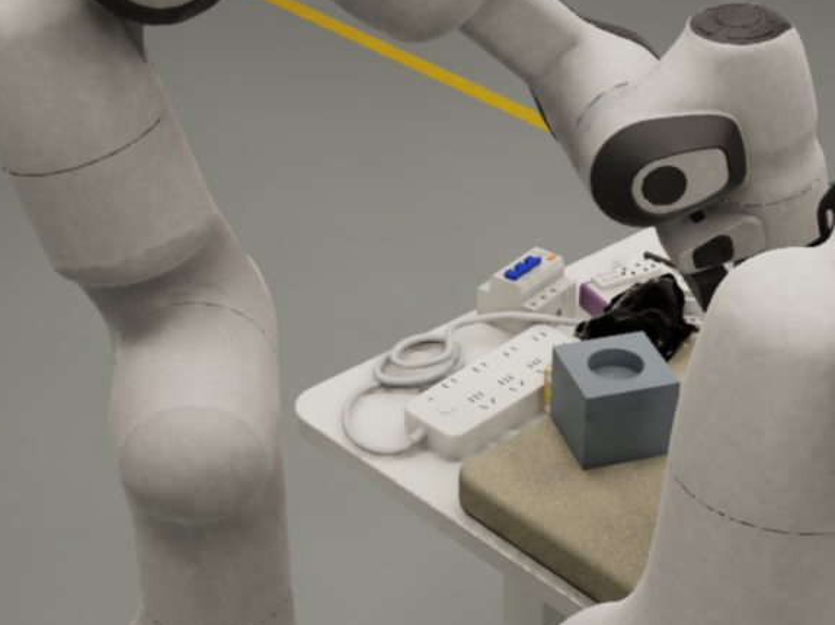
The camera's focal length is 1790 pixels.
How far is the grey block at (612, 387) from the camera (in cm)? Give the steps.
True span ≈ 12.0 cm
Opposite edges: (604, 337), (625, 462)
Span in the image = √((625 − 604)² + (462 − 337)²) = 127 px
Distance = focal length × true span ÷ span in the image = 1790 × 12.0 ÷ 127 = 169.1 cm
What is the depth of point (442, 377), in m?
1.82
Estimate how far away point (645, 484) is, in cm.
162.4
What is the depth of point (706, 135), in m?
1.23
